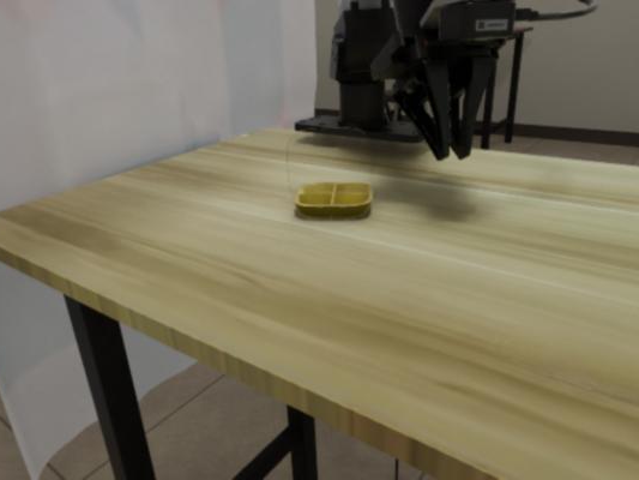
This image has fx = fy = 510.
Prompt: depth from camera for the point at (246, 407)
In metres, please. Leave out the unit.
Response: 1.31

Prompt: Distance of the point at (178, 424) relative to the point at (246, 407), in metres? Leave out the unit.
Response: 0.17

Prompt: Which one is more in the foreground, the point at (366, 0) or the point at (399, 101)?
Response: point at (399, 101)

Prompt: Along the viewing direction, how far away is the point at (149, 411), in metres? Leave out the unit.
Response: 1.31

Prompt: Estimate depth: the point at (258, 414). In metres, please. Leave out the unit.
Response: 1.29

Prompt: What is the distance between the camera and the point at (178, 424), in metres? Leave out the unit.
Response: 1.26

